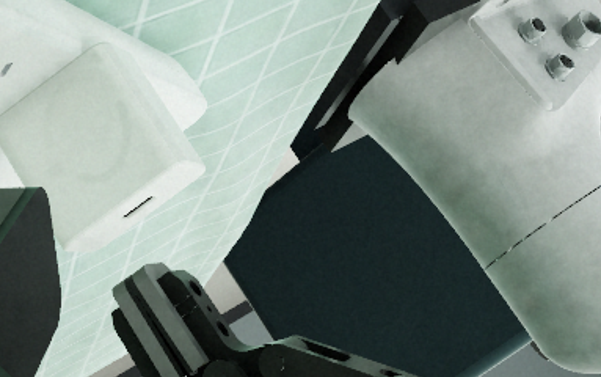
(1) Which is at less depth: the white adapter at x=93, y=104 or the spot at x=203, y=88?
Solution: The white adapter at x=93, y=104.
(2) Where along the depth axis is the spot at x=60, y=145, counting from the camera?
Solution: ~33.8 centimetres.
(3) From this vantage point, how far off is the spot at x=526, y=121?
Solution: ~62.4 centimetres.
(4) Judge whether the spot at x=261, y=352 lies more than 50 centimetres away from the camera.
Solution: No.
